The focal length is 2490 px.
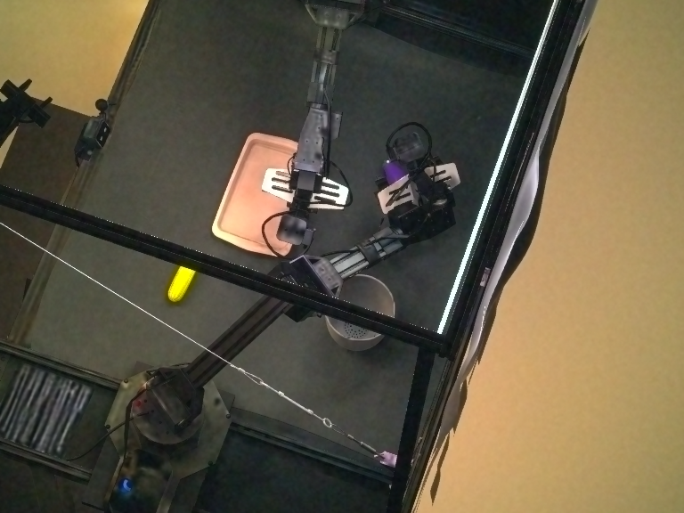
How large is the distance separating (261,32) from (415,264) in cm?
53.5

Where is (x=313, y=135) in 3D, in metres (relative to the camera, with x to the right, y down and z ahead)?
(-0.050, -0.206, 4.259)

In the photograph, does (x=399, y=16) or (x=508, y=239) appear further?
(x=399, y=16)

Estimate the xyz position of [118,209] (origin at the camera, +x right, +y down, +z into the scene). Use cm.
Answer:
(-40.3, -8.4, 449.6)

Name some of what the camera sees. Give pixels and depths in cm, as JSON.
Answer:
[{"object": "yellow corn", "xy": [183, 276], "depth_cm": 442.6}]

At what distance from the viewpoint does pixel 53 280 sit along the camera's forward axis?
14.578 ft

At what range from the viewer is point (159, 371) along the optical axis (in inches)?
165.95

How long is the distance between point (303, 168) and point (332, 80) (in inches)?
6.26

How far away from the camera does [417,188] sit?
4.325 m

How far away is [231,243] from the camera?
4.485 meters

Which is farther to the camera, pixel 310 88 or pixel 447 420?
pixel 310 88

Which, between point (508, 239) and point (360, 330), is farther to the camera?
point (360, 330)

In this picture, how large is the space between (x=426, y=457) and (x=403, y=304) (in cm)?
29.2

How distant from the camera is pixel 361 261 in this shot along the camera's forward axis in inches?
165.07

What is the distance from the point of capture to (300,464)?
14.276 feet

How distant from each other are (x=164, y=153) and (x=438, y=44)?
1.824 feet

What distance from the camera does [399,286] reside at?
4474mm

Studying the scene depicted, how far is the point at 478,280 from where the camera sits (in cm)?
311.0
